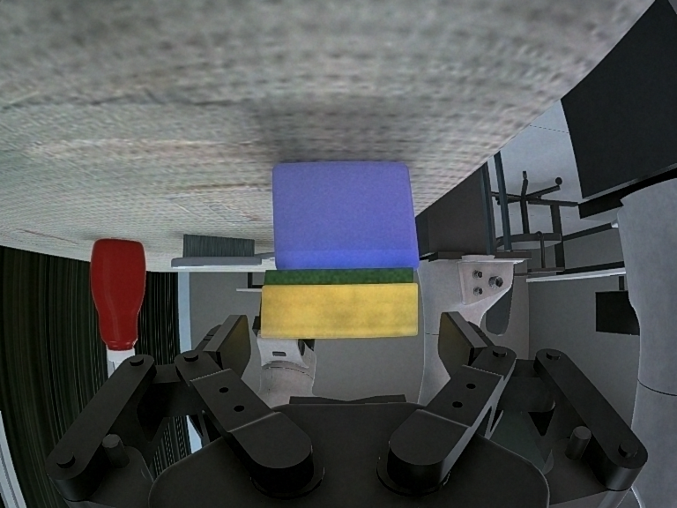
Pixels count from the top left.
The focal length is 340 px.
1. Tell me the distance from the camera to the yellow sponge block at (322, 291).
(A) 0.145 metres
(B) 0.275 metres
(A)
2. In this picture, how far from the camera is pixel (95, 290)?
(A) 2.891 metres
(B) 0.689 metres
(C) 1.412 metres
(D) 0.337 metres
(D)
3. What distance separates pixel (178, 356) from the camera?
(A) 0.101 metres
(B) 0.195 metres
(C) 0.027 metres
(D) 0.052 metres
(A)
4. In this picture, how far from the camera is the gray cleaning brush at (195, 254)?
(A) 0.350 metres
(B) 1.073 metres
(C) 0.613 metres
(D) 0.199 metres
(A)
5. Depth-wise, pixel (477, 179) or the red bottle at (115, 306): which comes first?
(A) pixel (477, 179)
(B) the red bottle at (115, 306)
(B)
6. What is the distance between pixel (281, 232) and the gray cleaning brush at (195, 254), measured point to point?
(A) 0.469 metres
(B) 0.113 metres
(C) 0.230 metres
(C)
7. how far is the red bottle at (115, 306) from pixel (178, 356) in real life
(A) 0.175 metres
(B) 0.617 metres
(C) 0.093 metres
(D) 0.329 metres
(D)
8. Is it more than 0.4 metres from the camera to pixel (640, 130)?
(A) No
(B) Yes
(A)
